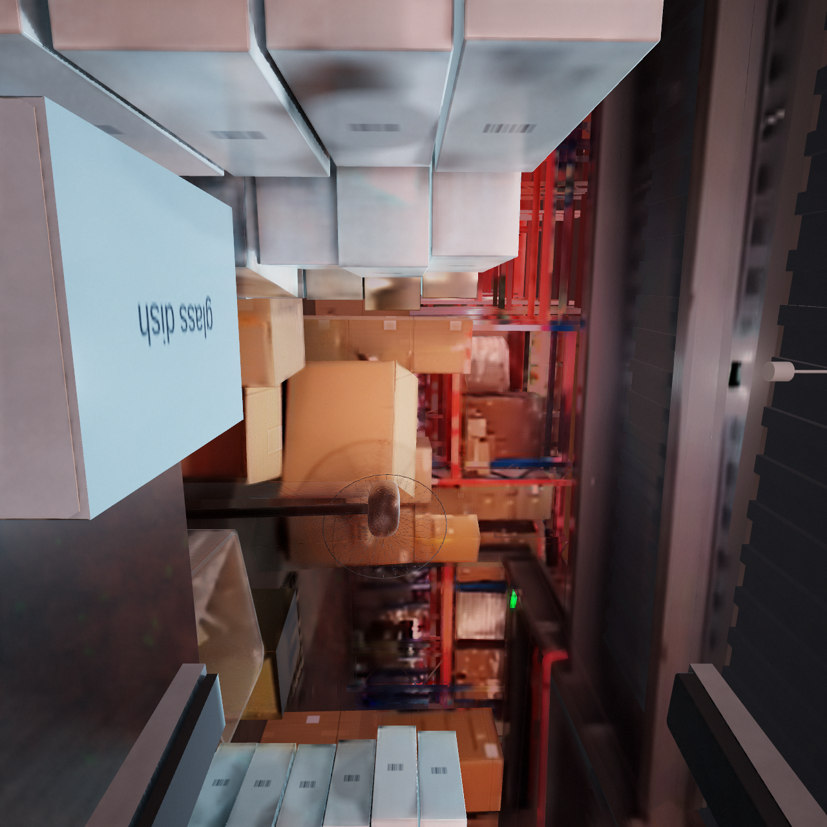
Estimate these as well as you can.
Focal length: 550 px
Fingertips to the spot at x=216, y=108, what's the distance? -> 236 mm
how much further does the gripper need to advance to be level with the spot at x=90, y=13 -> 125 mm
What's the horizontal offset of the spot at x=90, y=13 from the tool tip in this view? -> left 107 mm
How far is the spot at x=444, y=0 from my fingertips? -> 204 mm
